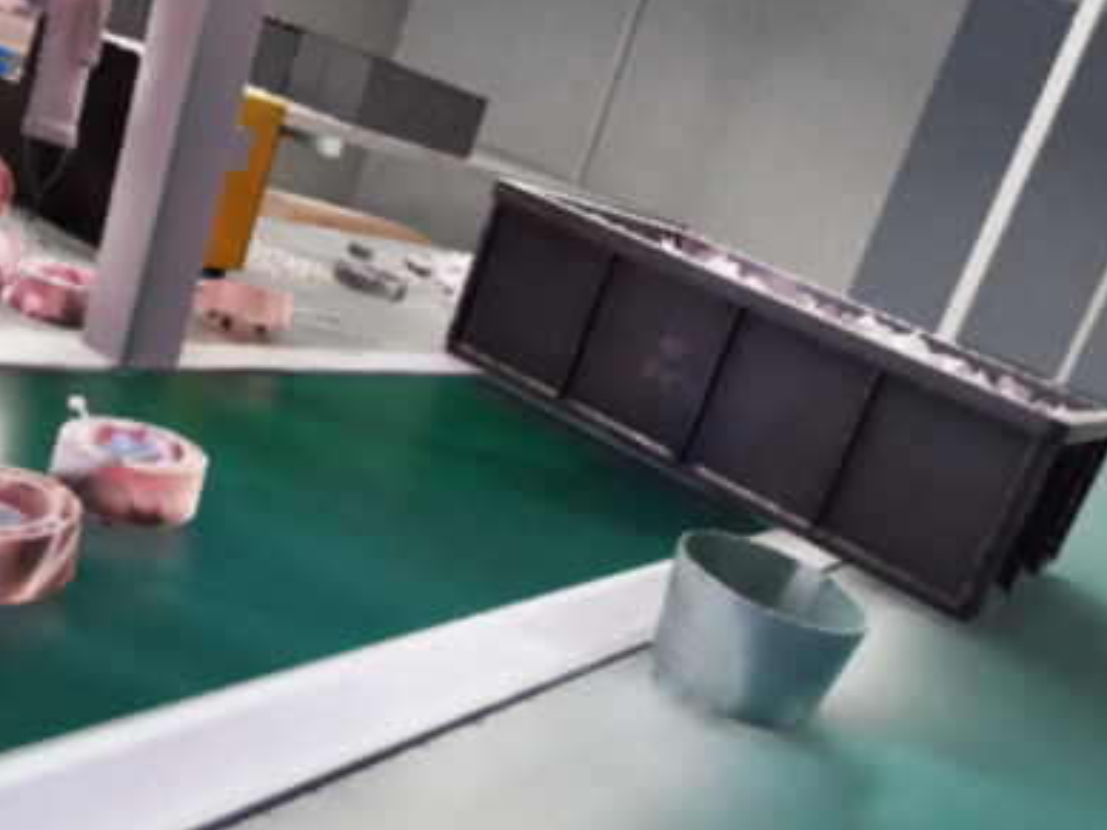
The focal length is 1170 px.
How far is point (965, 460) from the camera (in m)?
0.773
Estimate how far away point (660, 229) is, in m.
1.151
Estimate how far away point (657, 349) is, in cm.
87.9
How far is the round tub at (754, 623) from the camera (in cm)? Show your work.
Actual size ≈ 8.5 cm
Edges: (665, 589), (838, 676)
Size in pixels = sqrt((838 - 665)^2 + (676 - 589)^2) = 194 px
Depth = focal length * actual size / size in pixels = 1170 * 8.5 / 194 = 51.3 cm
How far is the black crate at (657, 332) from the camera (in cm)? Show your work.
Actual size ≈ 52.7 cm
Edges: (466, 276), (1069, 530)
Size in pixels = sqrt((1069 - 466)^2 + (530 - 276)^2) = 654 px
Depth = focal length * actual size / size in pixels = 1170 * 52.7 / 654 = 94.3 cm
